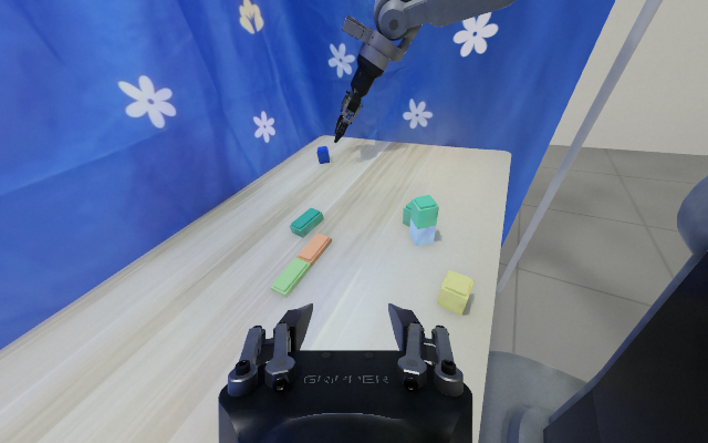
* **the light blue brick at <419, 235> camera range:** 36.6 centimeters
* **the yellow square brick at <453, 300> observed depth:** 27.6 centimeters
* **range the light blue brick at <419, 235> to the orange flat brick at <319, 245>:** 17.3 centimeters
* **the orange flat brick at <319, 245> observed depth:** 39.2 centimeters
